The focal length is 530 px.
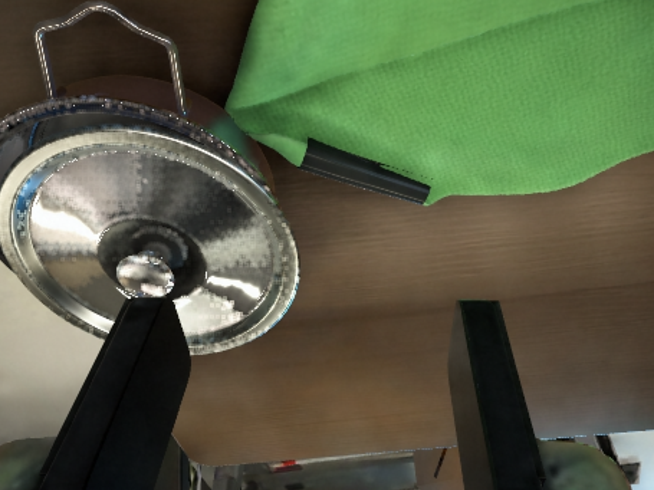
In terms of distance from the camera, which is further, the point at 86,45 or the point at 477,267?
the point at 477,267

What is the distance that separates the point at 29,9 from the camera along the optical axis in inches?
6.39

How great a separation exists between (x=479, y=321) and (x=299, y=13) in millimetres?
104

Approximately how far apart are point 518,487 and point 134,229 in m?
0.145

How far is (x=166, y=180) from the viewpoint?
0.167 meters

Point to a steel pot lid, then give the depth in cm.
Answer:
(131,236), 17.9 cm

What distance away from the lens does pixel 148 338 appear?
0.090 metres

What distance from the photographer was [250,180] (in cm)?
16.3

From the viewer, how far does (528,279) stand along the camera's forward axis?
9.44 inches

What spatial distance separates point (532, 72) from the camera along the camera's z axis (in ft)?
0.557

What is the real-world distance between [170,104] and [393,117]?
0.072 metres

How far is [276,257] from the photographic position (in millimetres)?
184

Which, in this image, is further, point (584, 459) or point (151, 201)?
point (151, 201)

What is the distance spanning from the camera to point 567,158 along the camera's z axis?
0.190 metres

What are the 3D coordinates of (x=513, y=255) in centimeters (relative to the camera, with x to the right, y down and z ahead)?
(8.3, 0.4, 22.9)

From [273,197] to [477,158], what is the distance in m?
0.075

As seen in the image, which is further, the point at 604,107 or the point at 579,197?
the point at 579,197

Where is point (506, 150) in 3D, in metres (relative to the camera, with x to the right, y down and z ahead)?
(0.065, -0.034, 0.186)
